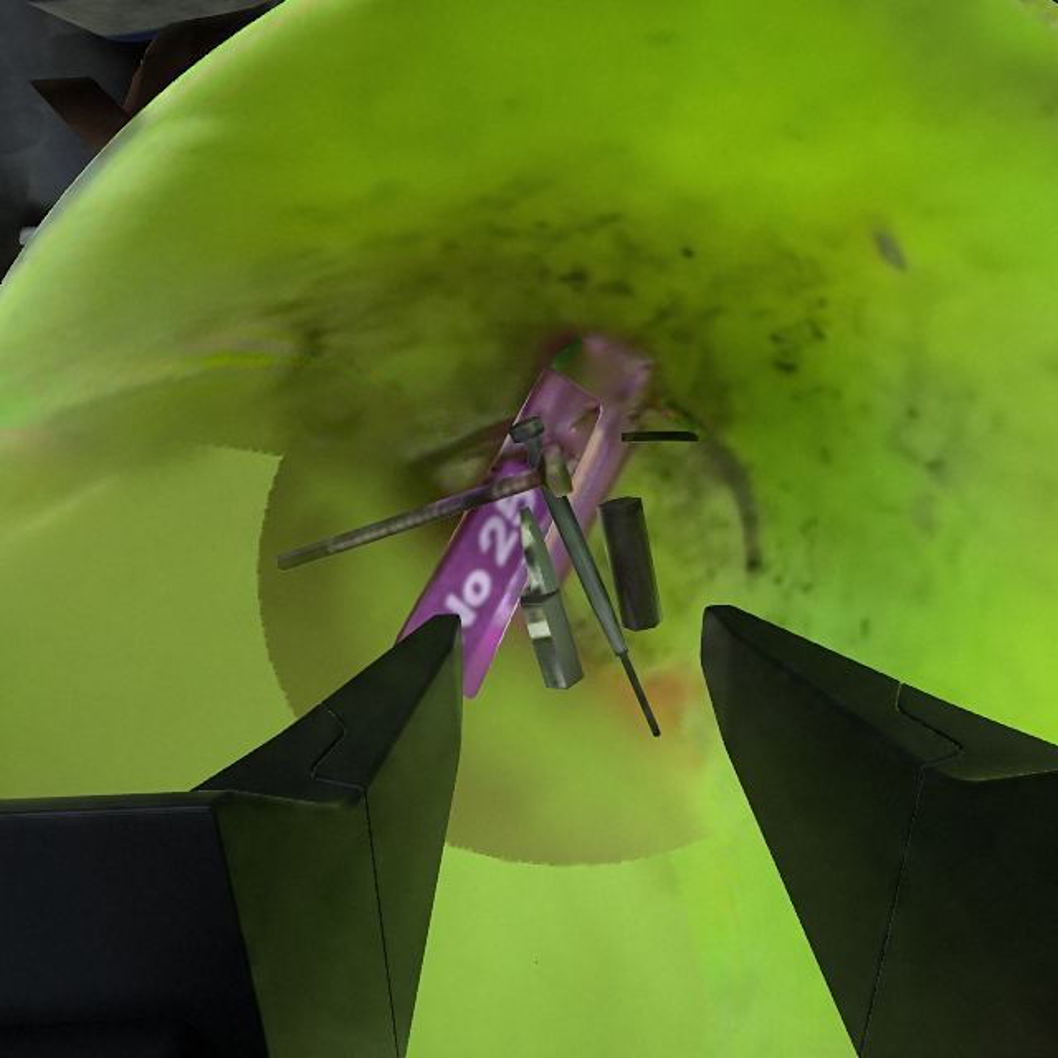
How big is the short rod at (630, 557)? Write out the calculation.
Real span ≈ 2.9 cm
Endpoints: (617, 497), (646, 629)
Apparent span = √((646 - 617)² + (629 - 497)²) = 135 px
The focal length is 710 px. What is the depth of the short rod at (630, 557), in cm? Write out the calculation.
Depth = focal length × real span / apparent span = 710 × 2.9 / 135 = 15.3 cm
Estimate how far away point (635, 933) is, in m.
0.140
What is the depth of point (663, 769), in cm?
15.9
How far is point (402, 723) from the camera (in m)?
0.071
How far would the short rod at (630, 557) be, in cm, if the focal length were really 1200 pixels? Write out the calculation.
Depth = focal length × real span / apparent span = 1200 × 2.9 / 135 = 25.8 cm
